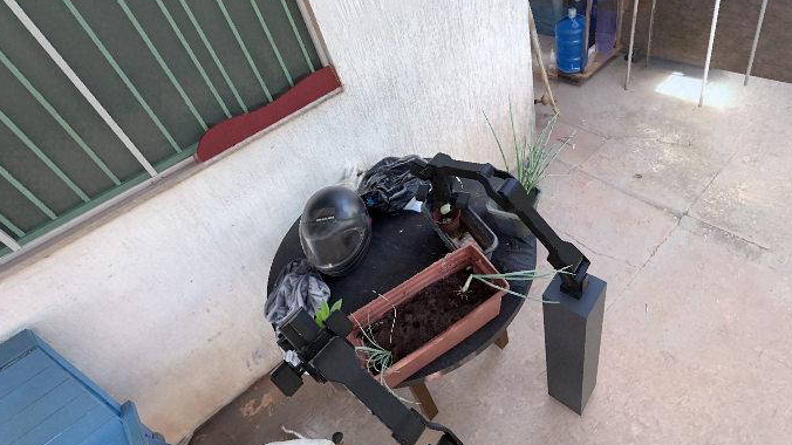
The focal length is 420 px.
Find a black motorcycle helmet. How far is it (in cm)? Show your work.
Pixel: (328, 246)
Opposite edges: (330, 274), (339, 185)
Size in pixels = √((339 − 330)² + (274 − 185)²) = 89 px
Real size ≈ 30.8 cm
Depth = focal length × real size ÷ size in pixels = 420 × 30.8 ÷ 89 = 145.3 cm
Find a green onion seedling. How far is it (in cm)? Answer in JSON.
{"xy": [462, 293], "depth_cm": 119.7}
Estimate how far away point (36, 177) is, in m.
1.25
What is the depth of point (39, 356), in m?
1.26
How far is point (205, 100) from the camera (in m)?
1.48
